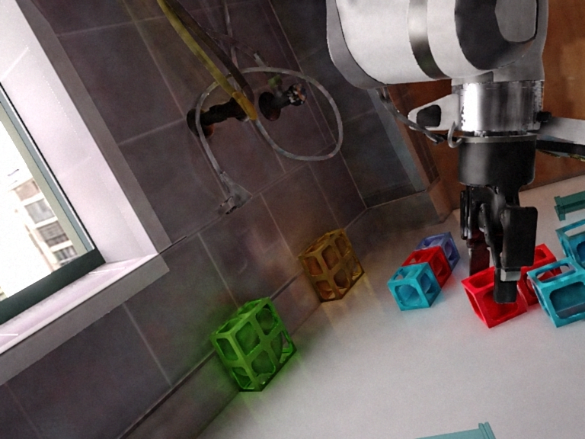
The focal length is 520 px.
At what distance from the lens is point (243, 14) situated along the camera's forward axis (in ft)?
3.02

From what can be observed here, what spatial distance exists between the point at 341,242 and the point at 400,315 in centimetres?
21.5

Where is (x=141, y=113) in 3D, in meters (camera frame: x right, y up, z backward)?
(-0.209, 0.146, -0.714)

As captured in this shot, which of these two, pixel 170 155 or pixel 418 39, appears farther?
pixel 170 155

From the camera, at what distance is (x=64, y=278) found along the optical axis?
716mm

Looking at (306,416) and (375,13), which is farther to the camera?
(306,416)

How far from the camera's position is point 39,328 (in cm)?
55.2

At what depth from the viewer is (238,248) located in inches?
31.00

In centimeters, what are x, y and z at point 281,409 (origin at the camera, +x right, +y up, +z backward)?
(-1.3, -22.4, -60.8)

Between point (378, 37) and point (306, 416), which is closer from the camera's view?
point (378, 37)

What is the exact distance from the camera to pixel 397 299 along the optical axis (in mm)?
695

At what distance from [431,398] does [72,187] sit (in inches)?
21.52

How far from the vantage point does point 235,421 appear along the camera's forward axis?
633mm

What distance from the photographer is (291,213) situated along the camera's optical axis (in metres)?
0.89

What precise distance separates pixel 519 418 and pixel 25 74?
689mm

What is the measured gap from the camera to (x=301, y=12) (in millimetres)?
960

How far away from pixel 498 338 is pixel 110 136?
1.720 ft
